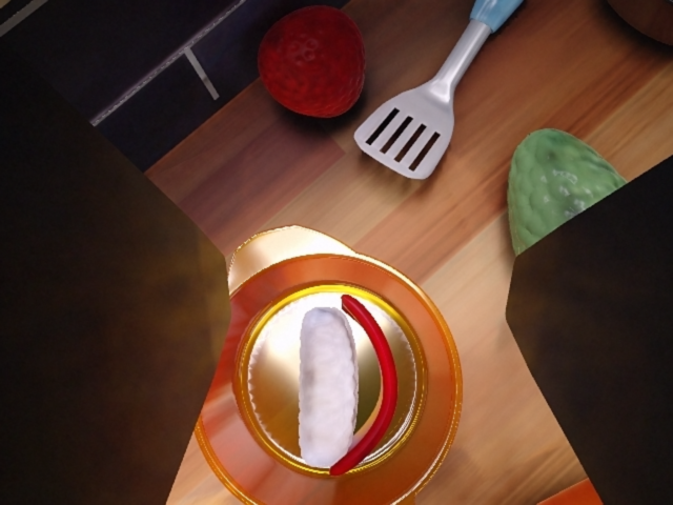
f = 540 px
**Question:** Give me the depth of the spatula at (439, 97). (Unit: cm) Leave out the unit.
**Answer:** 21.7

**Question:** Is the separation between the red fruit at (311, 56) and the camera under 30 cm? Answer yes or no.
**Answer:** Yes

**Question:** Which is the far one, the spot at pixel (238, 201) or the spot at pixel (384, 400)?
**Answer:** spot at pixel (238, 201)

